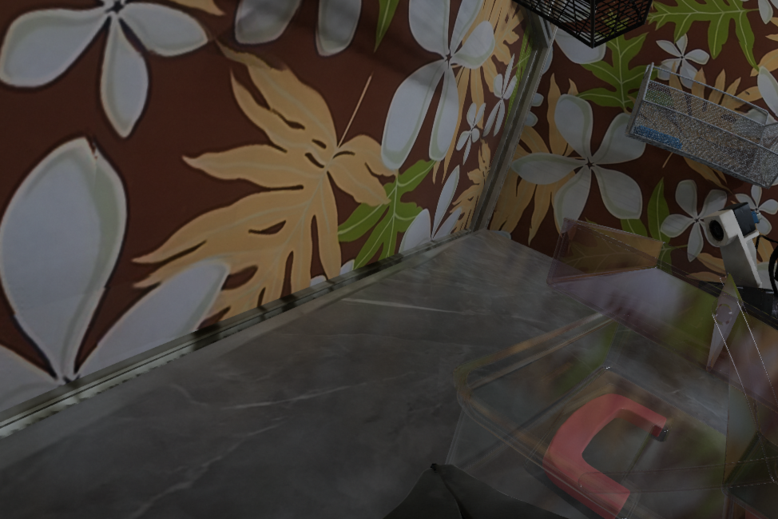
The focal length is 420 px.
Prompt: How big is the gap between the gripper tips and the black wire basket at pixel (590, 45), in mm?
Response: Around 398 mm

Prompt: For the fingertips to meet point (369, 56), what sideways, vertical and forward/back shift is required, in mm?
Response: Left by 36 mm, up by 189 mm, forward by 206 mm

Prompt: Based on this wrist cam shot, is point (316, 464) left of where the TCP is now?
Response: Yes

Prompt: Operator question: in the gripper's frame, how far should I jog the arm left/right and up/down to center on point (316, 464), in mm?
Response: Left by 45 mm, down by 35 mm

